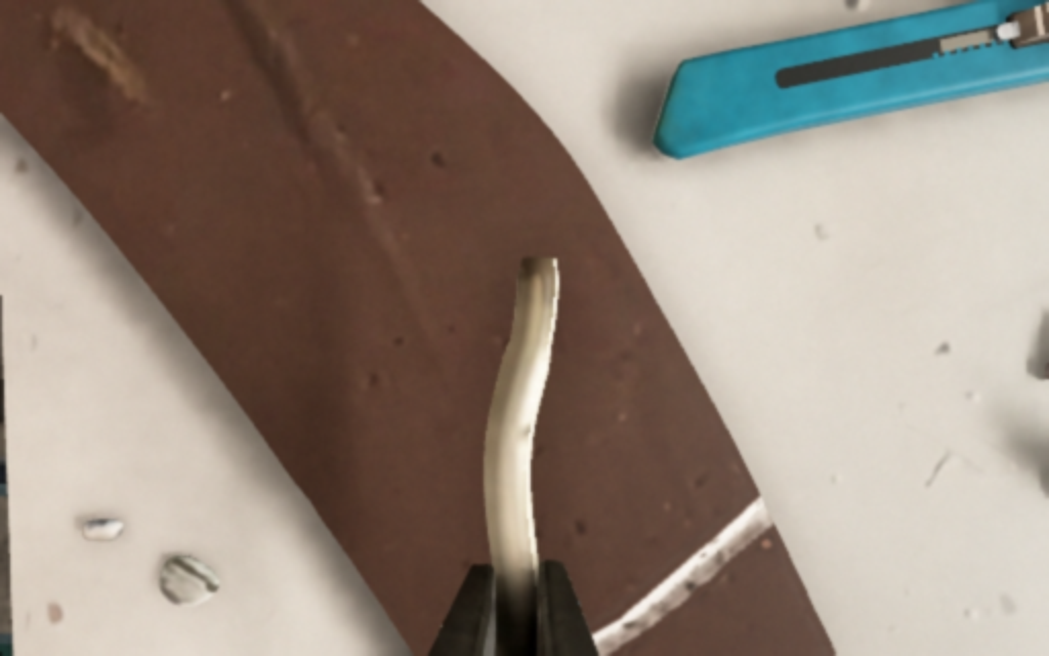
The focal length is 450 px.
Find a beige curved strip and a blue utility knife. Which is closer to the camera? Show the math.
Beige curved strip: at (511, 460), depth ≈ 8.4 cm
Blue utility knife: at (695, 109), depth ≈ 11.9 cm
Compare the depths: 8.4 < 11.9
Answer: beige curved strip
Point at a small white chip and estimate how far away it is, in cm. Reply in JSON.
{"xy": [89, 529], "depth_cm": 13.1}
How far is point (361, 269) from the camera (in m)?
0.115
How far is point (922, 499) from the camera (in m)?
0.131
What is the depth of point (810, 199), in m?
0.128
